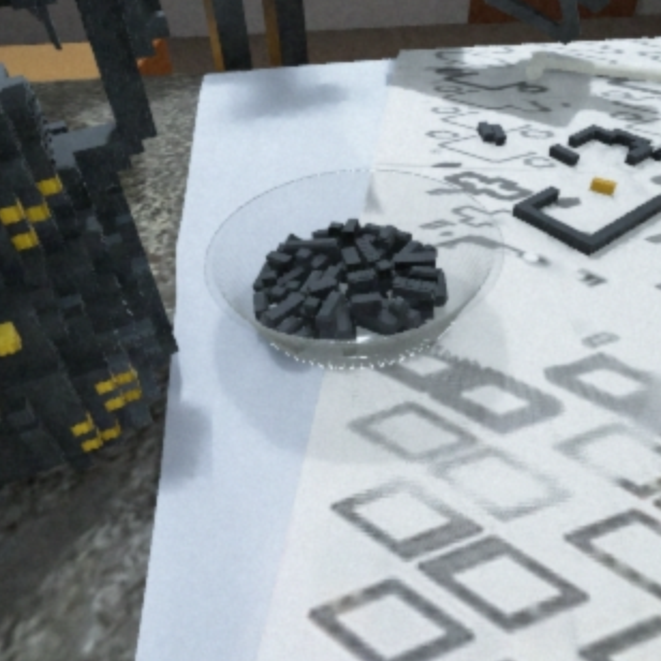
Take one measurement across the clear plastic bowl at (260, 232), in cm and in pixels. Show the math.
Real size ≈ 14.2 cm
Opposite edges: (203, 269), (502, 269)
Size in the image = 502 − 203 = 299 px
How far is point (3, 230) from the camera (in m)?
0.201
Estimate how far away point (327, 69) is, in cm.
57.0
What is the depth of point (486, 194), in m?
0.386
